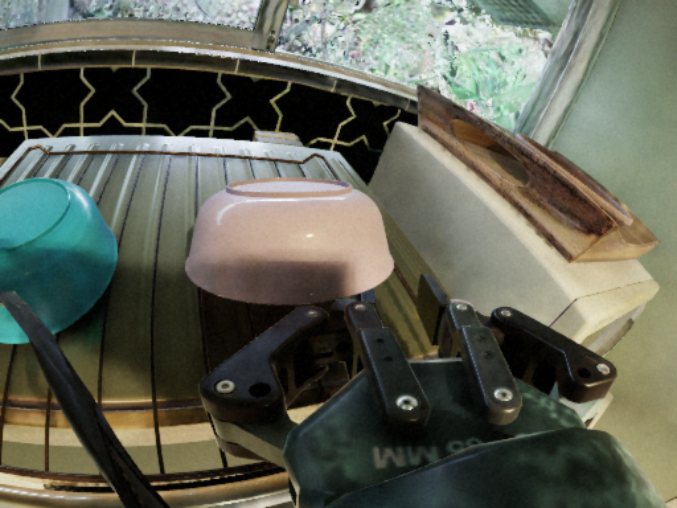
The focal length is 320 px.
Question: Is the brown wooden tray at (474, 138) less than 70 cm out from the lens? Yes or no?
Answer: Yes

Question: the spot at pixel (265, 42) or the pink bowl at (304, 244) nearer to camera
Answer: The pink bowl at (304, 244)

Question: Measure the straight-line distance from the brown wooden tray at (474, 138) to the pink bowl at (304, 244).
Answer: 51.6 cm

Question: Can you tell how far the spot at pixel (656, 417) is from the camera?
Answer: 44.4 cm

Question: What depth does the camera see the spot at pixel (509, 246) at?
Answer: 29.0 cm

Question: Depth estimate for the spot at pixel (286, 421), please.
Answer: 7.7 cm

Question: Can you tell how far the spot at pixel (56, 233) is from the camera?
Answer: 11.4 cm

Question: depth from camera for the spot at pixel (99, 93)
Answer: 33.1 cm

